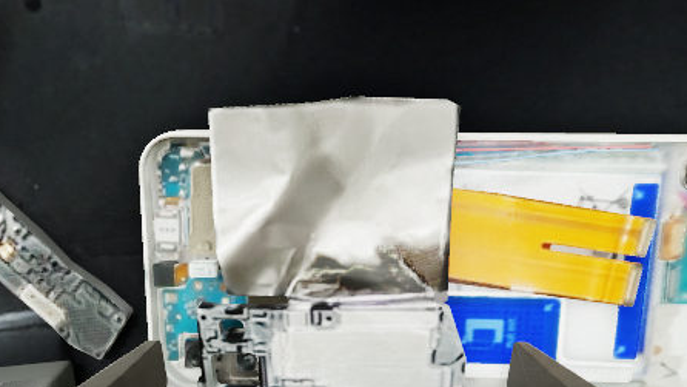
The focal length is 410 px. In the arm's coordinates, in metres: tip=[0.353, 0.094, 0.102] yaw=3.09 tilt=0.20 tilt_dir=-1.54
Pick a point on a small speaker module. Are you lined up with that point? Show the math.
Small speaker module: pixel (30, 245)
Going straight down, the gripper lands at: (336, 339)
Gap right in the image ≈ -0.087 m
Gap up in the image ≈ 0.022 m
Image right, in the arm's axes = (cos(yaw), sin(yaw)) = (cos(3.09), sin(3.09)) = (-0.999, 0.052)
Image up, in the arm's axes = (-sin(yaw), cos(yaw)) = (-0.052, -0.999)
Move = gap right × image right + gap up × image up = -0.087 × (-0.999, 0.052) + 0.022 × (-0.052, -0.999) = (0.086, -0.027) m
Target = tip + move = (0.353, 0.094) + (0.086, -0.027) = (0.439, 0.067) m
Length of the move = √(0.086² + (-0.027)²) = 0.090 m
Lined up (within 0.02 m)? 0.090 ≥ 0.02, so no
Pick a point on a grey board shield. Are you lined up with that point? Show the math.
Grey board shield: pixel (375, 332)
Going straight down, the gripper lands at: (336, 339)
Gap right in the image ≈ 0.010 m
Gap up in the image ≈ 0.003 m
Image right, in the arm's axes = (cos(yaw), sin(yaw)) = (cos(3.09), sin(3.09)) = (-0.999, 0.052)
Image up, in the arm's axes = (-sin(yaw), cos(yaw)) = (-0.052, -0.999)
Move = gap right × image right + gap up × image up = 0.010 × (-0.999, 0.052) + 0.003 × (-0.052, -0.999) = (-0.010, -0.002) m
Target = tip + move = (0.353, 0.094) + (-0.010, -0.002) = (0.343, 0.092) m
Length of the move = √((-0.010)² + (-0.002)²) = 0.010 m
Lined up (within 0.02 m)? 0.010 < 0.02, so yes
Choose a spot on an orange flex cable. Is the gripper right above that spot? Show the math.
Orange flex cable: pixel (493, 245)
Going straight down, the gripper lands at: (336, 339)
Gap right in the image ≈ 0.041 m
Gap up in the image ≈ 0.024 m
Image right, in the arm's axes = (cos(yaw), sin(yaw)) = (cos(3.09), sin(3.09)) = (-0.999, 0.052)
Image up, in the arm's axes = (-sin(yaw), cos(yaw)) = (-0.052, -0.999)
Move = gap right × image right + gap up × image up = 0.041 × (-0.999, 0.052) + 0.024 × (-0.052, -0.999) = (-0.042, -0.022) m
Target = tip + move = (0.353, 0.094) + (-0.042, -0.022) = (0.311, 0.072) m
Length of the move = √((-0.042)² + (-0.022)²) = 0.047 m
Lined up (within 0.02 m)? 0.047 ≥ 0.02, so no
